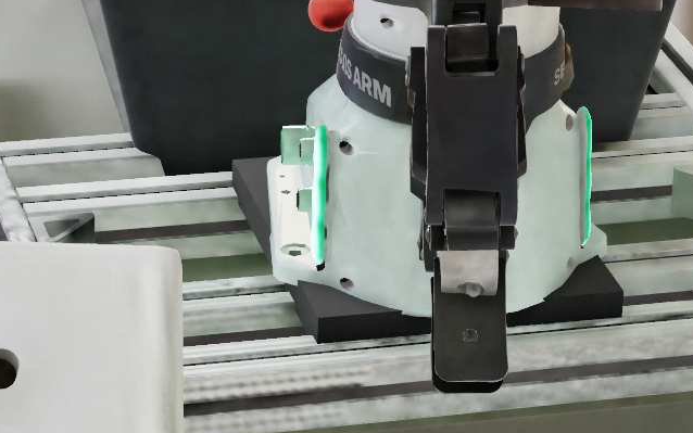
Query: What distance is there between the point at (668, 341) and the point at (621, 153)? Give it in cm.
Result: 24 centimetres.
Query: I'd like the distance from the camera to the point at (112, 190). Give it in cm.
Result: 207 centimetres.
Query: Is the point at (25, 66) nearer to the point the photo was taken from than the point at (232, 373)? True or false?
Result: False.
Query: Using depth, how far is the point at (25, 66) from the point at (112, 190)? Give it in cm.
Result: 28 centimetres.
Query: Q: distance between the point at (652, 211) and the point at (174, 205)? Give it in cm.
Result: 29 centimetres.
